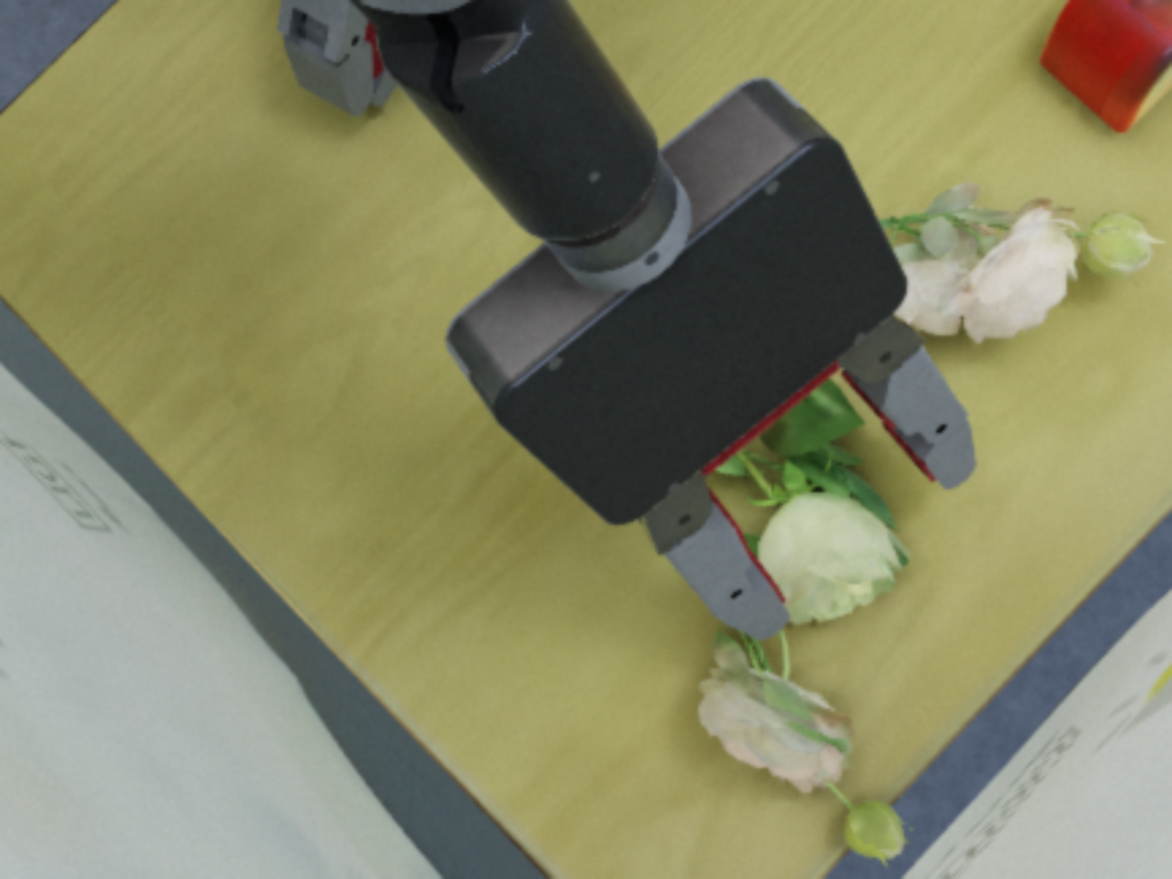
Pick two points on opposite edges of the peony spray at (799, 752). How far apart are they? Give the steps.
True span ~ 12.6 cm
Endpoints: (713, 641), (887, 864)
Apparent span = sqrt((887 - 713)**2 + (864 - 641)**2) = 283 px
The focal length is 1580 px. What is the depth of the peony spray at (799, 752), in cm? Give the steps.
Distance from the camera = focal length * true span / apparent span = 1580 * 12.6 / 283 = 70.3 cm
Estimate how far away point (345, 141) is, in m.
0.853
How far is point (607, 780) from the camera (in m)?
0.771
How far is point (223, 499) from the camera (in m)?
0.821
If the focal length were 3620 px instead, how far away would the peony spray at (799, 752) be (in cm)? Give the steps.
Distance from the camera = focal length * true span / apparent span = 3620 * 12.6 / 283 = 161.2 cm
